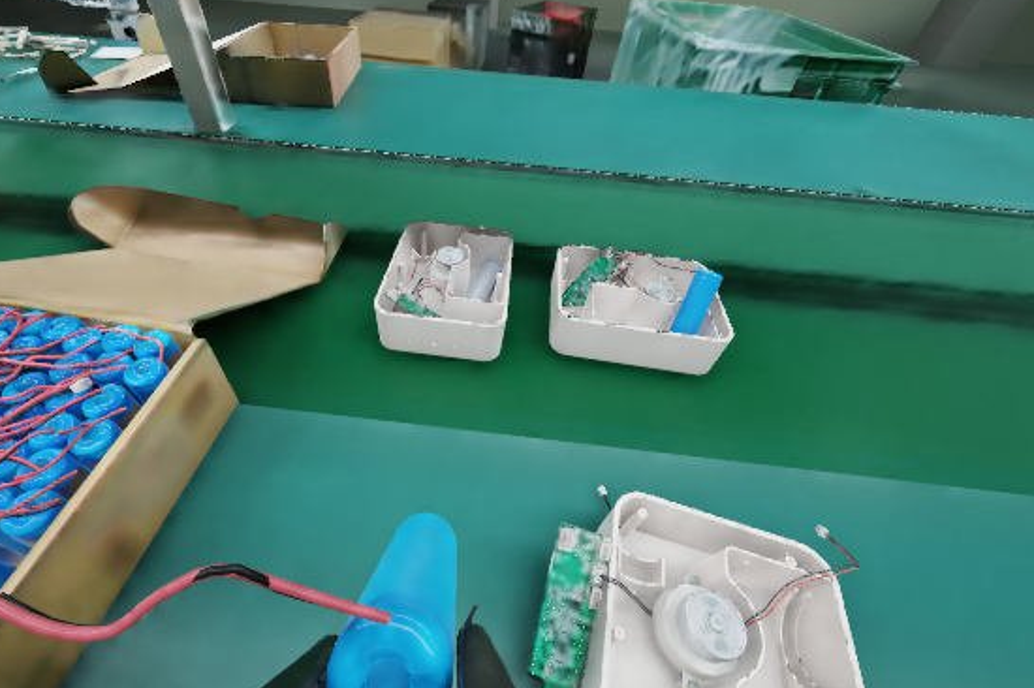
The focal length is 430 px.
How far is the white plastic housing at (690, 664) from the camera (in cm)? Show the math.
Real span ≈ 12.9 cm
Edges: (528, 664), (858, 664)
Apparent span = 858 - 528 = 330 px
Distance from the camera = focal length × real span / apparent span = 430 × 12.9 / 330 = 16.8 cm
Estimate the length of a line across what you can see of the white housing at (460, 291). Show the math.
Real span ≈ 10.5 cm
Edges: (382, 283), (507, 296)
Apparent span = √((507 - 382)² + (296 - 283)²) = 126 px
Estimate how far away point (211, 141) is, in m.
0.591
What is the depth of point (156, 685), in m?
0.189
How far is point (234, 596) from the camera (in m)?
0.212
